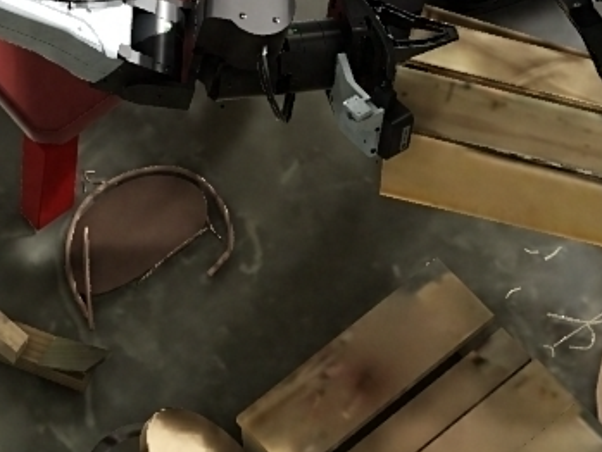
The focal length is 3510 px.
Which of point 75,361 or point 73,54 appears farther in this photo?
point 75,361

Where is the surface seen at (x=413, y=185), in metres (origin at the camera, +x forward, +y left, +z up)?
(2.838, -0.091, 0.033)

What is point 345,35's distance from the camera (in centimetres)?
278.3

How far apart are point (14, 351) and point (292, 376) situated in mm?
242

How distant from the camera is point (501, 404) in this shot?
286.3 cm

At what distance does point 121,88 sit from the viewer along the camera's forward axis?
2.779m

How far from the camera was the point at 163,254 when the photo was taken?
9.893ft

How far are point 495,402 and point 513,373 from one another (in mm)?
35

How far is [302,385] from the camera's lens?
287.3cm

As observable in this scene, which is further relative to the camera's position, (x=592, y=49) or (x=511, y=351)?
(x=511, y=351)

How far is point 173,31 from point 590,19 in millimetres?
338

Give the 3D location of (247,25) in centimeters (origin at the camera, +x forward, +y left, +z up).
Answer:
(270.5, 4.1, 15.5)

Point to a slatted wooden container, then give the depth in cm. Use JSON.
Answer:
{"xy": [495, 66], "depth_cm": 282.3}

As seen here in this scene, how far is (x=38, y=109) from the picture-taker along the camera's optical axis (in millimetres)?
2938

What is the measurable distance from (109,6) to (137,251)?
1.093ft

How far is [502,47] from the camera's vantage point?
2.841m

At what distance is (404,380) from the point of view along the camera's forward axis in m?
2.873
